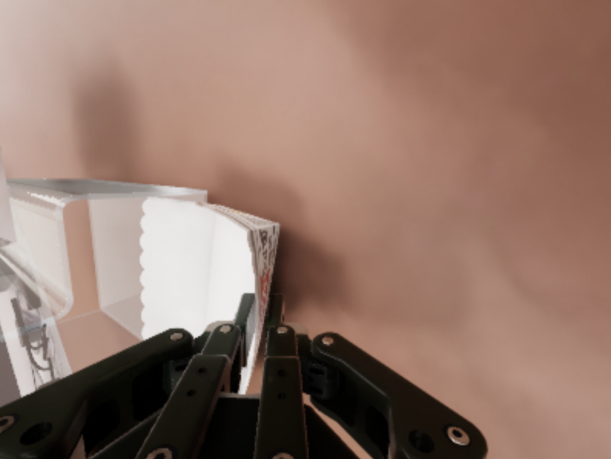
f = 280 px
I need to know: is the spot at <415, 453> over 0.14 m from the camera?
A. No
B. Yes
A
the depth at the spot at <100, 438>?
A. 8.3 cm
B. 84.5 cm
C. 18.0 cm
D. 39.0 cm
A
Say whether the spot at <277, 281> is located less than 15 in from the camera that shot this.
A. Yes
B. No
A
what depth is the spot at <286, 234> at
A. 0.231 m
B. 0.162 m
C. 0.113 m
B
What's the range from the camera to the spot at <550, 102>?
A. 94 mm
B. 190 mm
A
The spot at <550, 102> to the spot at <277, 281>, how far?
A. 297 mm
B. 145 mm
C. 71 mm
B
